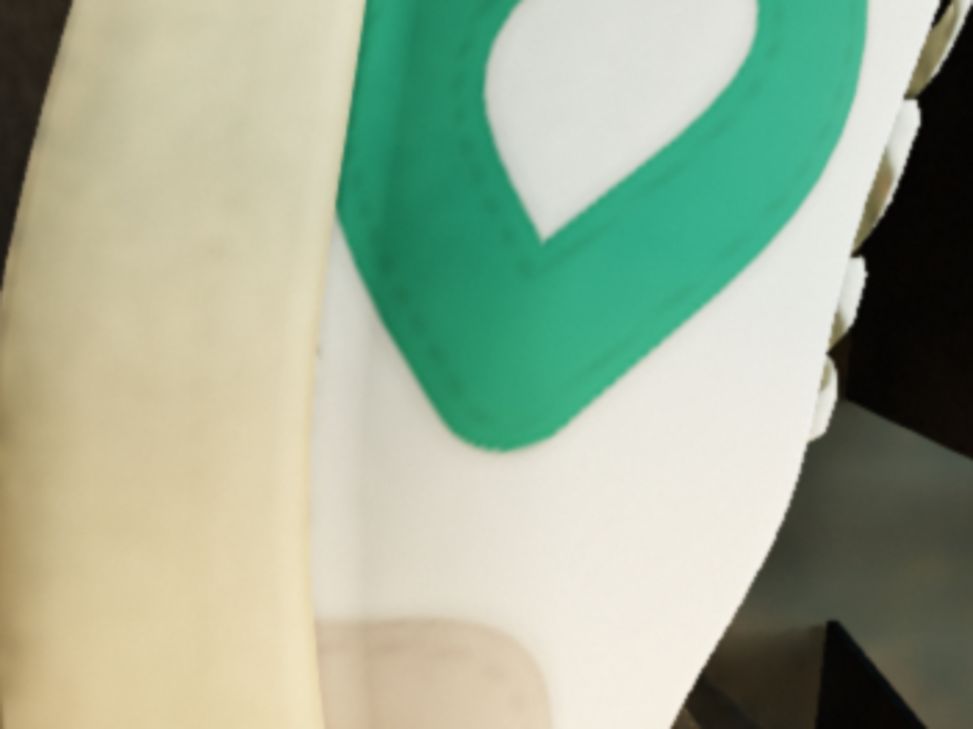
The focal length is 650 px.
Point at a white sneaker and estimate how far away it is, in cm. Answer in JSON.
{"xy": [295, 284], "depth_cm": 3.8}
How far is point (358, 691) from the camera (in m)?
0.041
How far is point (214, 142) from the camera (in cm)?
3.9
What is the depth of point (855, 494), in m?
0.219
